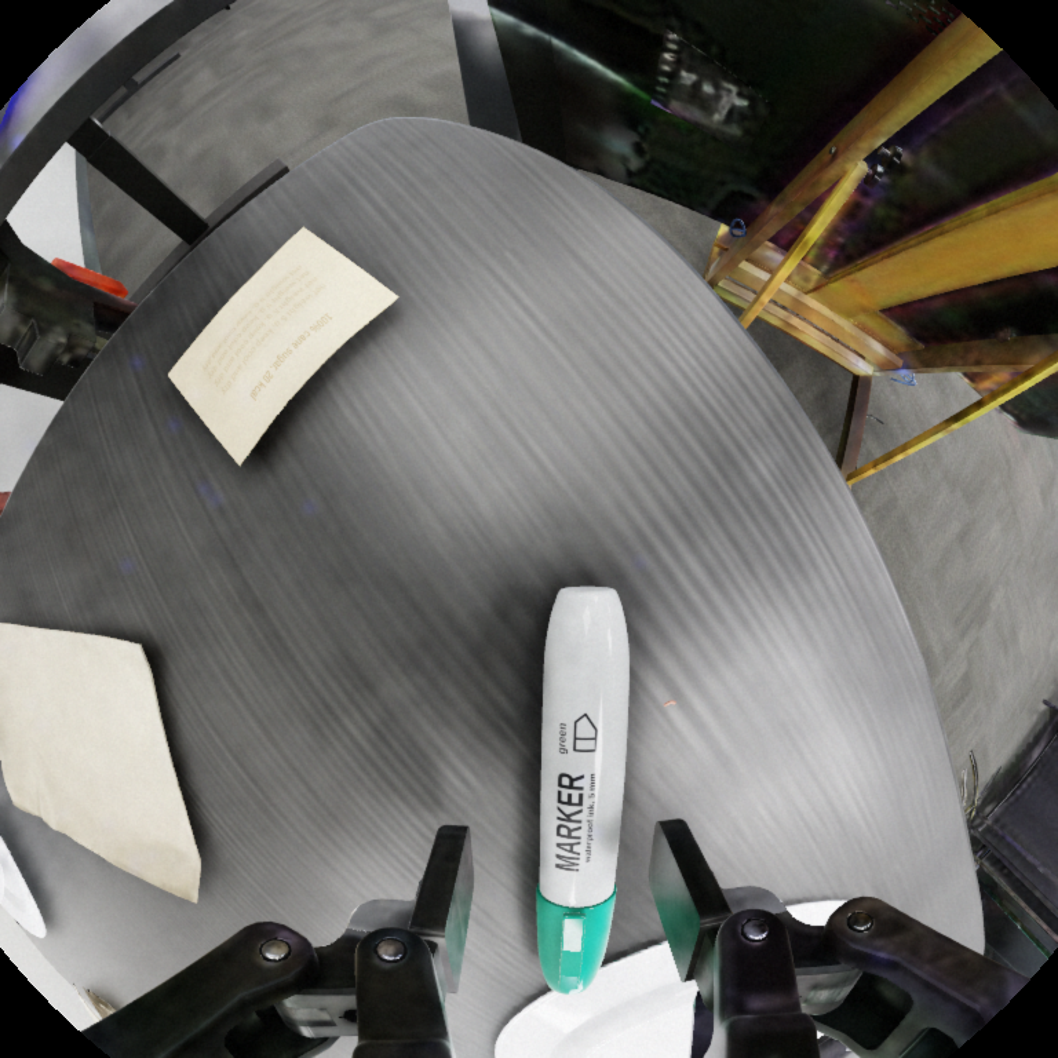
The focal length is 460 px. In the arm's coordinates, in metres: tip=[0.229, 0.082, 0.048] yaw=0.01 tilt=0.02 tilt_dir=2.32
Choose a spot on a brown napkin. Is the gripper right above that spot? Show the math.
Brown napkin: at (119, 768)
Spot straight below the gripper: (557, 817)
Gap right in the picture: about -0.164 m
Gap up in the picture: about -0.012 m (measured in the arm's xy plane; from this camera angle, the point appears above the landing spot)
Picture right, in the arm's axes = (cos(yaw), sin(yaw)) = (cos(0.01), sin(0.01)) = (1.000, 0.010)
Picture up, in the arm's axes = (-sin(yaw), cos(yaw)) = (-0.010, 1.000)
Move = gap right * picture right + gap up * picture up = -0.164 * (1.000, 0.010) + (-0.012) * (-0.010, 1.000) = (-0.164, -0.014) m
New position = tip + move = (0.229, 0.082) + (-0.164, -0.014) = (0.065, 0.068) m
Length of the move = sqrt((-0.164)^2 + (-0.014)^2) = 0.165 m
Lined up (within 0.02 m)? 0.165 >= 0.02, so no
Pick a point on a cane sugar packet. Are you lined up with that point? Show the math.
Cane sugar packet: at (278, 302)
Spot straight below the gripper: (557, 817)
Gap right in the picture: about -0.077 m
Gap up in the picture: about 0.143 m
Picture right, in the arm's axes = (cos(yaw), sin(yaw)) = (cos(0.01), sin(0.01)) = (1.000, 0.010)
Picture up, in the arm's axes = (-sin(yaw), cos(yaw)) = (-0.010, 1.000)
Move = gap right * picture right + gap up * picture up = -0.077 * (1.000, 0.010) + 0.143 * (-0.010, 1.000) = (-0.078, 0.142) m
New position = tip + move = (0.229, 0.082) + (-0.078, 0.142) = (0.151, 0.224) m
Length of the move = sqrt((-0.078)^2 + 0.142^2) = 0.162 m
Lined up (within 0.02 m)? 0.162 >= 0.02, so no
